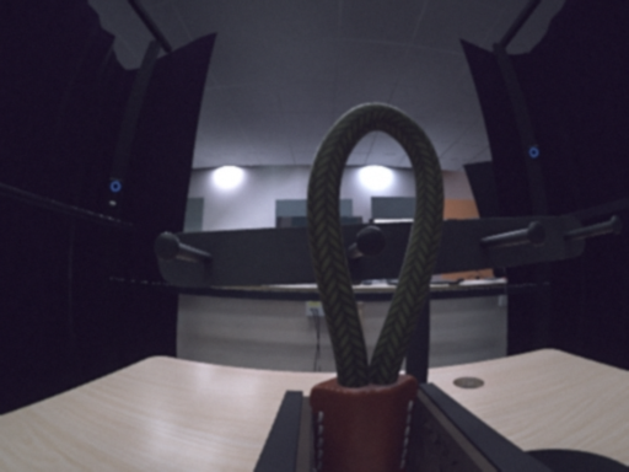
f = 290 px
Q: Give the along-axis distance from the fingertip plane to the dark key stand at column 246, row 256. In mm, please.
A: 58 mm.
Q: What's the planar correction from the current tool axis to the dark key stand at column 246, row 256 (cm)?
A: 4.2 cm to the left; 4.8 cm up.
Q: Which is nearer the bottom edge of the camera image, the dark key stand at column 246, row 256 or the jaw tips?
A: The jaw tips.
